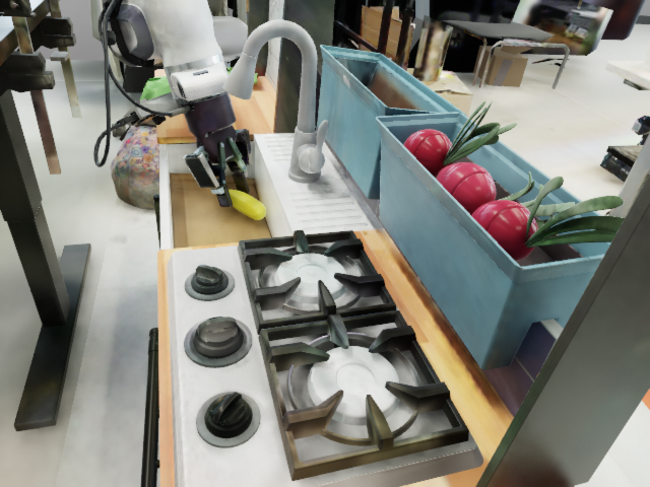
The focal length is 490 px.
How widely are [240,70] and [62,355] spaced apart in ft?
2.713

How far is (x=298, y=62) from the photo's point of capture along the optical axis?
802mm

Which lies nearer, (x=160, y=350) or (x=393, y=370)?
(x=393, y=370)

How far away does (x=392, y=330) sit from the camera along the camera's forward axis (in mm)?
432

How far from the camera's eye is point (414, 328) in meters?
0.486

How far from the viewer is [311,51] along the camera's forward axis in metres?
0.626

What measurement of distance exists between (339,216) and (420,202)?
0.215 metres

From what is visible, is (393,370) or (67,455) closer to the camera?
(393,370)

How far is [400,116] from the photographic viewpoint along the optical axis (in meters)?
0.515

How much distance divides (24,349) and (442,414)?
43.36 inches

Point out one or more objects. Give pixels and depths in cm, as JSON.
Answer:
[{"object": "grey tap faucet", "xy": [242, 73], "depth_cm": 61.6}, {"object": "tap lever", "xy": [306, 159], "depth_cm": 67.0}, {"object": "stove knob", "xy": [232, 416], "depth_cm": 35.5}, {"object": "radish", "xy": [495, 214], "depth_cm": 36.6}]

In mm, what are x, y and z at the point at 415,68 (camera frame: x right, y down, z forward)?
(458, -883, 2456)

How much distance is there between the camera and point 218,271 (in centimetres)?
47.9

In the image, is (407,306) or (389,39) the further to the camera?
(389,39)

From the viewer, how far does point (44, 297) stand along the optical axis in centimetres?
111.0

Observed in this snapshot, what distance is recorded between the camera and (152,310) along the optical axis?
50.38 inches

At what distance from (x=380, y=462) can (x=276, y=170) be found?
49.1 centimetres

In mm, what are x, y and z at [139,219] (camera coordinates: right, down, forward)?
(-619, -80, 1627)
